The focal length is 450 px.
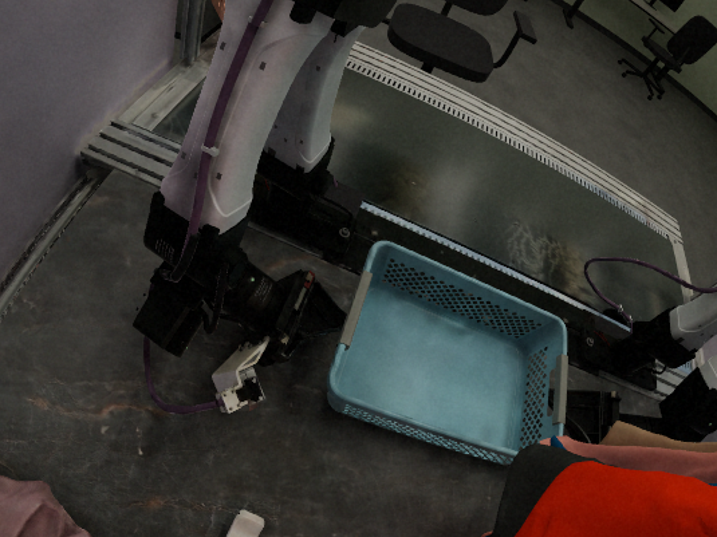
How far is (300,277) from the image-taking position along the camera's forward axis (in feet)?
1.556

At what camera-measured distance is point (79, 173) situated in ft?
2.089

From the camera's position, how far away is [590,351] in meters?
0.677

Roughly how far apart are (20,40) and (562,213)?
951 millimetres

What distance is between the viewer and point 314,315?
0.511 metres

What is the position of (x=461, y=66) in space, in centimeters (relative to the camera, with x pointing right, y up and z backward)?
(41.0, 80.6, -164.7)

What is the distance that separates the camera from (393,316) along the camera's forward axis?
2.015 ft

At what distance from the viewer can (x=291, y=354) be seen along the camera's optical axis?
45.0cm

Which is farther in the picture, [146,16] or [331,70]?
[146,16]

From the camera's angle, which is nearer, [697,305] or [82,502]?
[82,502]

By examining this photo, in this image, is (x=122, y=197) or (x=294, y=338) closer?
(x=294, y=338)

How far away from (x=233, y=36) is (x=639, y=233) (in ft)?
3.332

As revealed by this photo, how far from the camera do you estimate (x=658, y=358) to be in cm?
58.6

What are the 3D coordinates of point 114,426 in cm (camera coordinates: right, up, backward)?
(-26.9, -17.4, -42.8)

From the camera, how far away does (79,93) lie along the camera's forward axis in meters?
0.536

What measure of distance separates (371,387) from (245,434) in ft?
0.546

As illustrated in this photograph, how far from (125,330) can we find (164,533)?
0.784 ft
